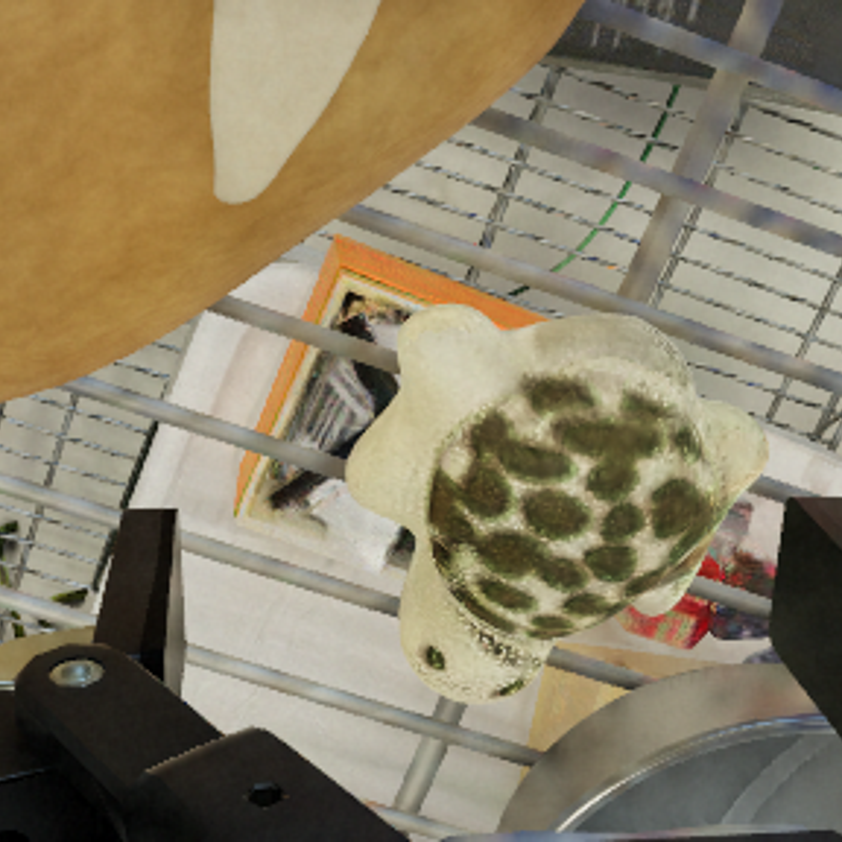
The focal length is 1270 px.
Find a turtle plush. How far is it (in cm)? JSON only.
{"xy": [545, 428], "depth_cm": 17.2}
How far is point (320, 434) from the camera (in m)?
0.606
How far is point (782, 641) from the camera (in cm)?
16.2
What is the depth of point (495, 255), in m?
0.195
